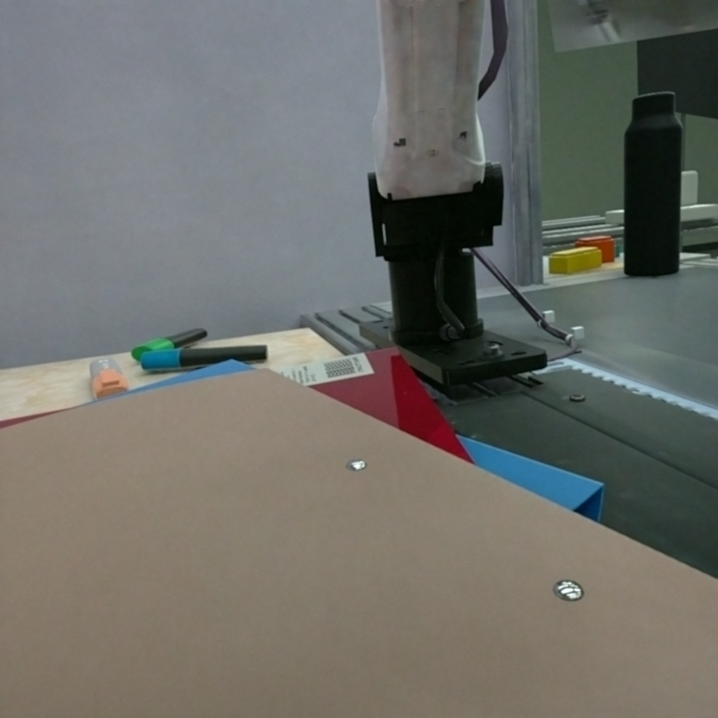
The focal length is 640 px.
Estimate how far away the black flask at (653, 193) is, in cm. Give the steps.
Real size ≈ 21.4 cm
Endpoints: (653, 93), (653, 276)
Size in the image = 276 - 93 = 183 px
Depth = focal length · real size / size in the image = 640 · 21.4 / 183 = 74.8 cm
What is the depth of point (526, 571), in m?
0.16
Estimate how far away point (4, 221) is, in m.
0.67
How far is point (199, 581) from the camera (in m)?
0.16
